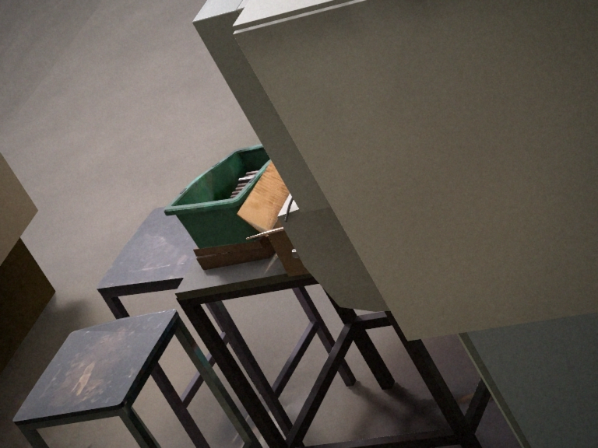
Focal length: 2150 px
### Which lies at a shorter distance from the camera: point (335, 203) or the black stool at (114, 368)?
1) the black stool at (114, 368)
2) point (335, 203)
2

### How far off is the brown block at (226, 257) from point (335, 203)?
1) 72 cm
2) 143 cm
1

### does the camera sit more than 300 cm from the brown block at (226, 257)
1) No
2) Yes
2

